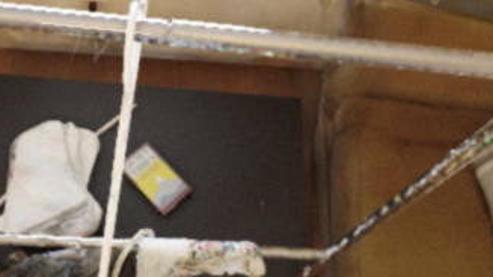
[request] What depth would a depth sensor at the camera report for the clothes rack at column 400, row 57? Roughly is fine.
[reply] 2 feet
[request] Of the white hanger at column 110, row 211 and the white cloth at column 58, row 205, which has the smaller depth?
[reply] the white hanger
[request] Compare the depth of the white floral cloth at column 172, row 252 and the yellow book. Which is farther?
[reply] the yellow book
